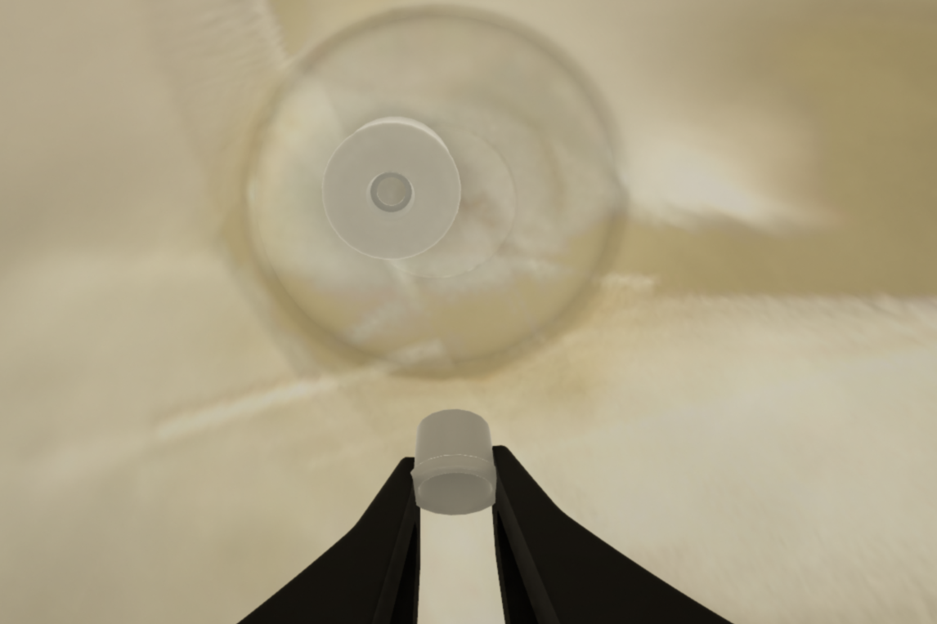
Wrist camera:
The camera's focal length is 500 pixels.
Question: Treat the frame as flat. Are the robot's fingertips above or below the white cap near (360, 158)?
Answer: below

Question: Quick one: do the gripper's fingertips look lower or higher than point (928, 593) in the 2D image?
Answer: higher

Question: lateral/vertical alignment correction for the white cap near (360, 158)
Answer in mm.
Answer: 34 mm to the left / 54 mm up

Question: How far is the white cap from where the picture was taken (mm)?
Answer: approximately 190 mm

